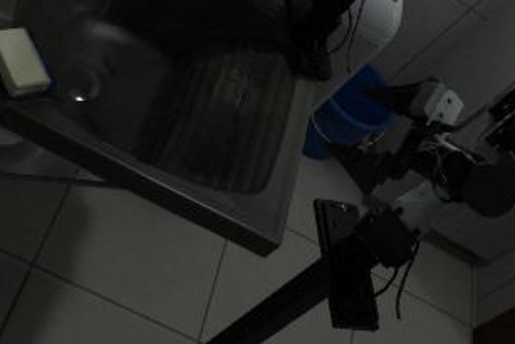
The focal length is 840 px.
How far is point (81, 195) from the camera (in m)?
2.12
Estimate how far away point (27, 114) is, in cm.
112.3
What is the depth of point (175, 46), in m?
1.57
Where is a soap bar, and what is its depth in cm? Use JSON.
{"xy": [17, 42], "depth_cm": 113.1}
